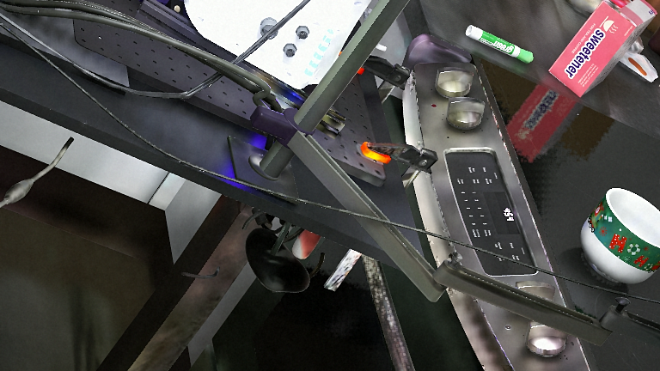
Say the depth of the dark cord at pixel <182, 45>.
=> Approximately 2.66 m.
what is distance of the pink sweetener box at pixel <614, 21> to the camera
=> Approximately 3.47 m.
what depth is the spot at pixel <350, 355> at
=> Approximately 3.21 m.
